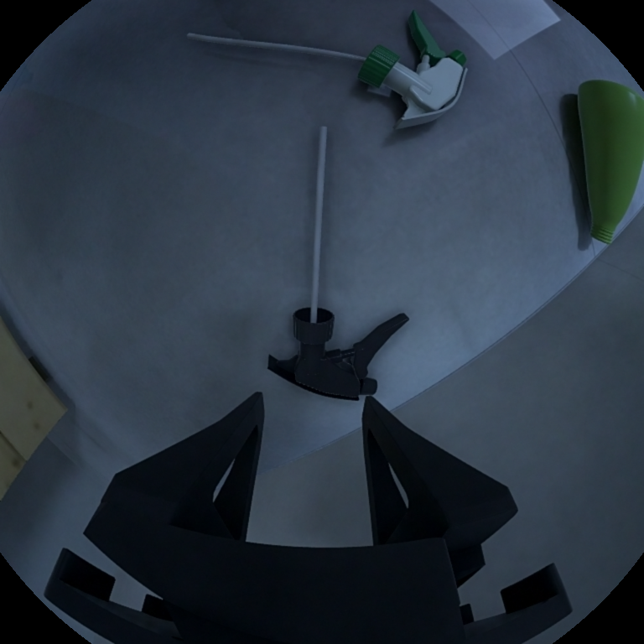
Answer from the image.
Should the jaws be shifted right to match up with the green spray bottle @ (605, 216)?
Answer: yes
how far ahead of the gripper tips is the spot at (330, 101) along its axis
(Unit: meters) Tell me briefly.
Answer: Close to 0.093 m.
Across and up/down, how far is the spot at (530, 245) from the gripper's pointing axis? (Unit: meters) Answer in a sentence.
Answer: It's 0.176 m right and 0.067 m up in the gripper's frame.
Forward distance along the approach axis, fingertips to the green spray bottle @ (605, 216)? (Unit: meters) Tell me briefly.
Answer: 0.062 m.
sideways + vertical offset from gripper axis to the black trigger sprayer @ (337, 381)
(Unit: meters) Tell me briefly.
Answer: The gripper should go 0.016 m right and 0.044 m down.
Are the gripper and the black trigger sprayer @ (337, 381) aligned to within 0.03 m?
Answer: no
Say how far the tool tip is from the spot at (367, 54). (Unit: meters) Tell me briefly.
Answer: I'd put it at 0.219 m.
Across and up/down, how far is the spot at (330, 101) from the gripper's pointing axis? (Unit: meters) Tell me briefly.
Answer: You'd move 0.010 m right and 0.154 m up.
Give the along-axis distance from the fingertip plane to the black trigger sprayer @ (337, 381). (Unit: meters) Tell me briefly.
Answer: About 0.074 m, forward only.
